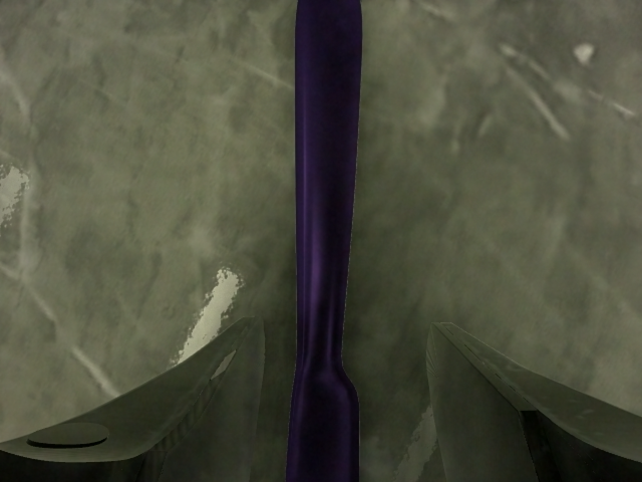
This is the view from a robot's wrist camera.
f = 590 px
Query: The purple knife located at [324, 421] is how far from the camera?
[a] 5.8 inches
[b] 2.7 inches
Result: a
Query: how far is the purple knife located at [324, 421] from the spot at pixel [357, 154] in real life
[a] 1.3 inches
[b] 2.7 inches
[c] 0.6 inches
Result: b
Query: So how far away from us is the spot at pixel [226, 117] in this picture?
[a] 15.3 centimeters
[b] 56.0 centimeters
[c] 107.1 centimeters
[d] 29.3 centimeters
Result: a
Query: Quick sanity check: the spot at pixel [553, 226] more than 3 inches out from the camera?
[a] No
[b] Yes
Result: b
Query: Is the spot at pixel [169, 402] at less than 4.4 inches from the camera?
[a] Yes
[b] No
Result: a
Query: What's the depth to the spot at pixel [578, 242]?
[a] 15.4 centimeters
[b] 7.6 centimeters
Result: a
